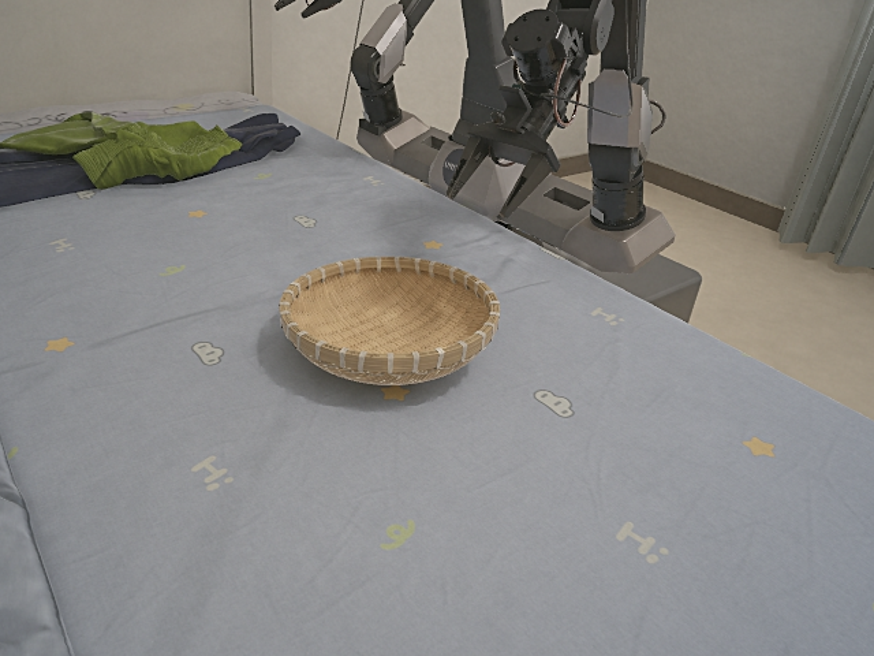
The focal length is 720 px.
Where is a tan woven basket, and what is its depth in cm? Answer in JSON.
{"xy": [336, 325], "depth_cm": 99.5}
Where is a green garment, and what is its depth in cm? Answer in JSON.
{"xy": [186, 146], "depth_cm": 153.0}
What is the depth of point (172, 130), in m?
1.55
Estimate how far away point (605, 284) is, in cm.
115.7
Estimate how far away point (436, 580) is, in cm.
64.2
